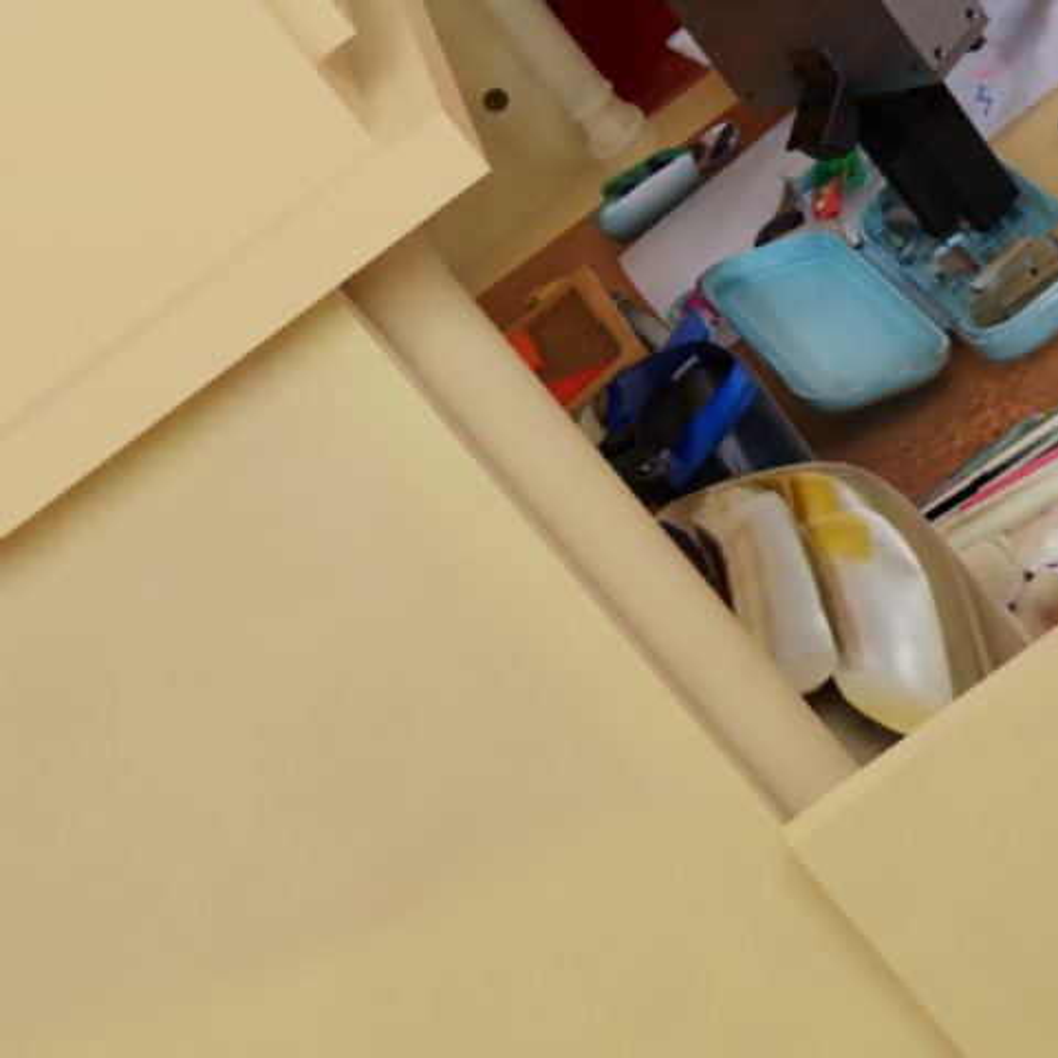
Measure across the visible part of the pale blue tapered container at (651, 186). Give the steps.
Physical size ≈ 6.4 cm
Edge pixels: (597, 226), (691, 158)
Size in pixels = √((691 − 597)² + (226 − 158)²) = 116 px
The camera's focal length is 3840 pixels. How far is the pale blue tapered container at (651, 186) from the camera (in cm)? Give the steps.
Distance from the camera = focal length × physical size / size in pixels = 3840 × 6.4 / 116 = 211.9 cm
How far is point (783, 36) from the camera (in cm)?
176.8
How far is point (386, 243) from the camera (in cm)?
97.5
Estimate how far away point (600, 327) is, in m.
1.96
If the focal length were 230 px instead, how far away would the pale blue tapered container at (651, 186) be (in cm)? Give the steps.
Distance from the camera = focal length × physical size / size in pixels = 230 × 6.4 / 116 = 12.7 cm
